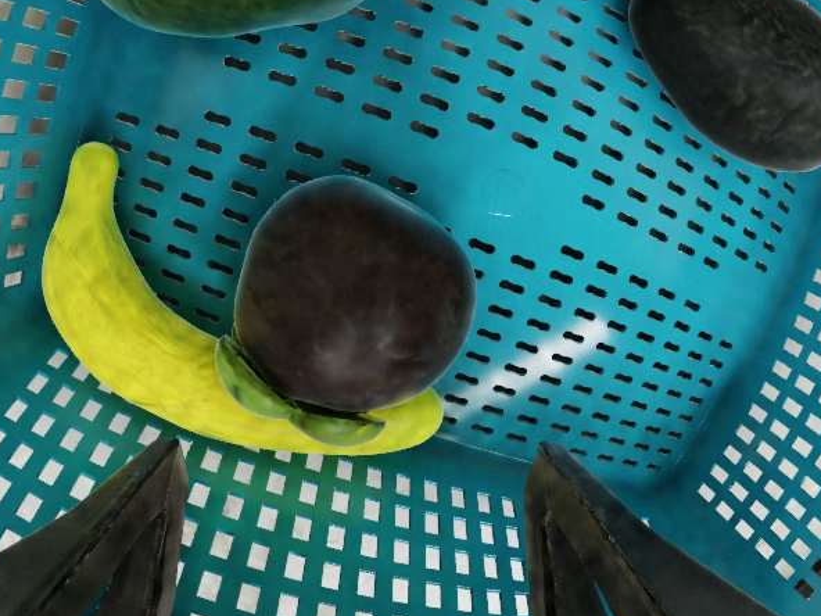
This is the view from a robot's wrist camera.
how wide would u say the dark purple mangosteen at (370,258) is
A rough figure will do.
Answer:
About 6 cm
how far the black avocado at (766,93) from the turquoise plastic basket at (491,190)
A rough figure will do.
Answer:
About 9 cm
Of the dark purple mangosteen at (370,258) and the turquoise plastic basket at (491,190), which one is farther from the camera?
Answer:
The turquoise plastic basket
